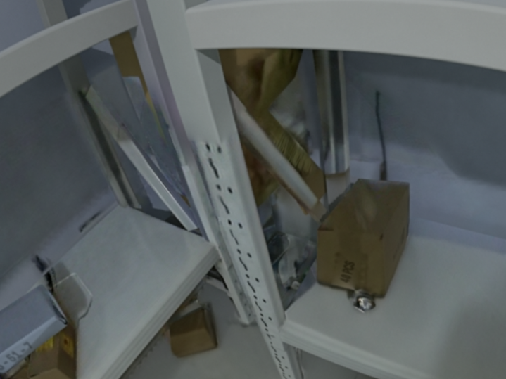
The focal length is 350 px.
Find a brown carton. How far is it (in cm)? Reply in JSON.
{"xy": [360, 236], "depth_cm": 61.5}
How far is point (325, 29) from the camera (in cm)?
23.5
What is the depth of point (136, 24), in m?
0.477
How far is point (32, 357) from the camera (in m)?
0.525
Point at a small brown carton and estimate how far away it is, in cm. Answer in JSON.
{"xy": [197, 333], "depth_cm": 96.2}
